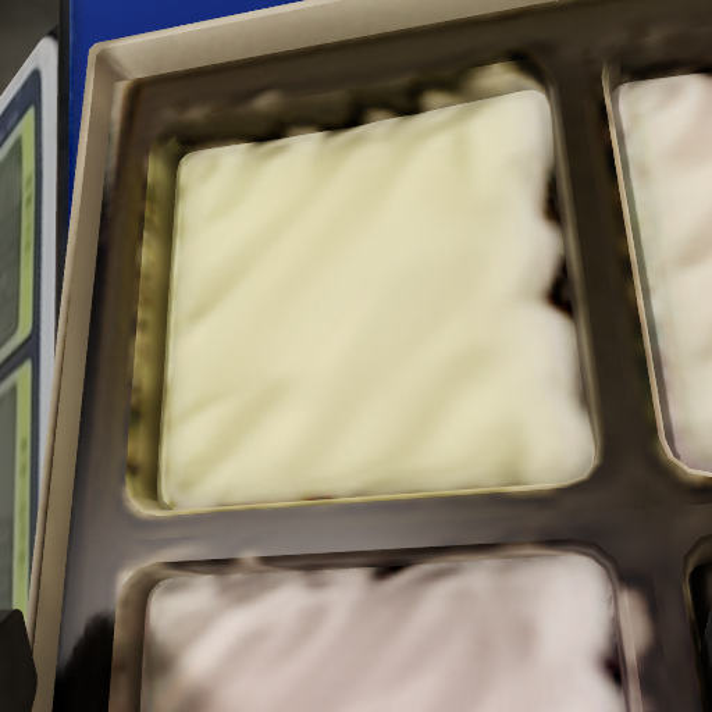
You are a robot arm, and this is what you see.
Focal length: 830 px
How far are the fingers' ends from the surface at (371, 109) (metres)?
Approximately 0.090 m.
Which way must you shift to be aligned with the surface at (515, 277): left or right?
It's right for the surface at (515, 277).
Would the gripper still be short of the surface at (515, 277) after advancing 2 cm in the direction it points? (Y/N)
Y
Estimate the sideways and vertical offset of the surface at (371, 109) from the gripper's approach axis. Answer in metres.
To line the gripper up with the surface at (371, 109) in its own frame, it should move 0.001 m to the right and 0.057 m up.
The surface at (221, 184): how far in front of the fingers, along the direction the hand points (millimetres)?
67 mm more.
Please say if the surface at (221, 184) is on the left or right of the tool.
It's left for the surface at (221, 184).
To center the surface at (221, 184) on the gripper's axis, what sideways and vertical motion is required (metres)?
Move 0.026 m to the left and 0.044 m up.
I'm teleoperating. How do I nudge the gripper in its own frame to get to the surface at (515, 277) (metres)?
The hand-frame displacement from the fingertips to the surface at (515, 277) is 0.024 m to the right, 0.035 m up and 0.043 m forward.
